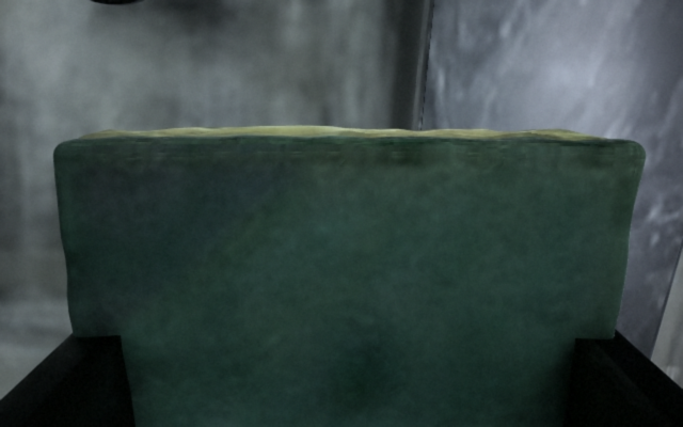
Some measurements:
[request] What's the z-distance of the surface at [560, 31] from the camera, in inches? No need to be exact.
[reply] Its depth is about 5 inches.
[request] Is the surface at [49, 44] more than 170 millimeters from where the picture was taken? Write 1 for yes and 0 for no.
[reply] 1
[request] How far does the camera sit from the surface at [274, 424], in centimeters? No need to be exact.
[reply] 6 centimeters.
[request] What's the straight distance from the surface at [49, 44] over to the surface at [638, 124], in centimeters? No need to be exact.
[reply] The distance is about 29 centimeters.
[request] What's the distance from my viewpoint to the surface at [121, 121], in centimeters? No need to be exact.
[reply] That's 27 centimeters.
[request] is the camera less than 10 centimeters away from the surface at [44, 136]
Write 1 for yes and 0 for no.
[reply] 0
